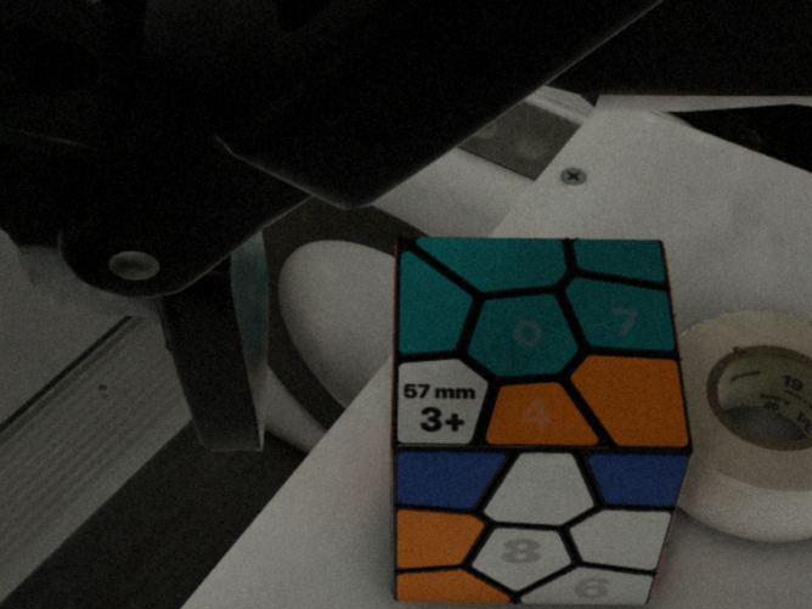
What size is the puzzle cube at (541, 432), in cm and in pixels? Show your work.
Actual size ≈ 7.9 cm
Opposite edges: (539, 603), (544, 238)
Size in pixels = √((544 − 539)² + (603 − 238)²) = 365 px
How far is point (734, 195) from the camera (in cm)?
38.1
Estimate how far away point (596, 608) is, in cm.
30.1
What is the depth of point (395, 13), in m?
0.079
